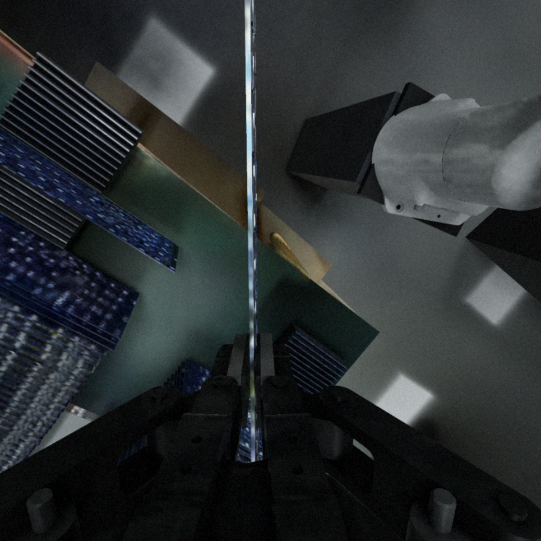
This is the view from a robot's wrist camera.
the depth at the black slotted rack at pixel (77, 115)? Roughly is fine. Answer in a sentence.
In this image, the depth of the black slotted rack at pixel (77, 115) is roughly 43 centimeters.
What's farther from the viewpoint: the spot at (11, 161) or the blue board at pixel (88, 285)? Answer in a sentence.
Out of the spot at (11, 161) and the blue board at pixel (88, 285), the one further from the camera is the blue board at pixel (88, 285).
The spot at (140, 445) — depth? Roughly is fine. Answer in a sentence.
The image puts the spot at (140, 445) at a depth of 49 centimeters.
